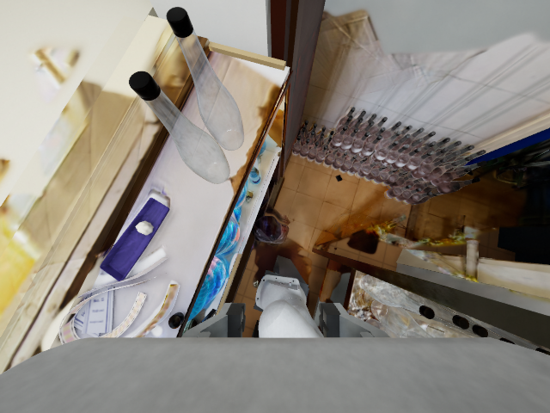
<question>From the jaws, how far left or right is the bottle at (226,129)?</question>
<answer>left by 0.124 m</answer>
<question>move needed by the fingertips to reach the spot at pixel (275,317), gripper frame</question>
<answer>left by 0.004 m / down by 0.164 m / forward by 0.267 m</answer>
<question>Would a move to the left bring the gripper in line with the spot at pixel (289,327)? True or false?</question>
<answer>false</answer>
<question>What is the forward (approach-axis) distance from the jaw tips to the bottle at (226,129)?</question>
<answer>approximately 0.263 m</answer>
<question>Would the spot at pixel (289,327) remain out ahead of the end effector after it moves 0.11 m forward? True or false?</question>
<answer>true</answer>
